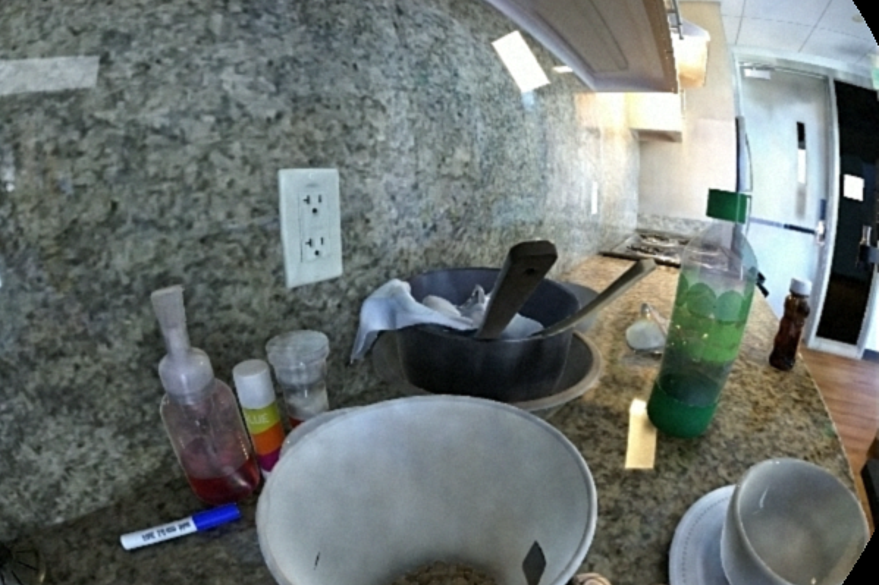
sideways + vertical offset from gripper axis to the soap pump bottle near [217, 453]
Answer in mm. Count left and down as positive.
152, 34

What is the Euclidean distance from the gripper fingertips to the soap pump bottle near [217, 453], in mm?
190

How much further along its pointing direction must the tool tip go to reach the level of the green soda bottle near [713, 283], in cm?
12.4

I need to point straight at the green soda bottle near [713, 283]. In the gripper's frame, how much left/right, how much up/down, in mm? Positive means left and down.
-257, -95

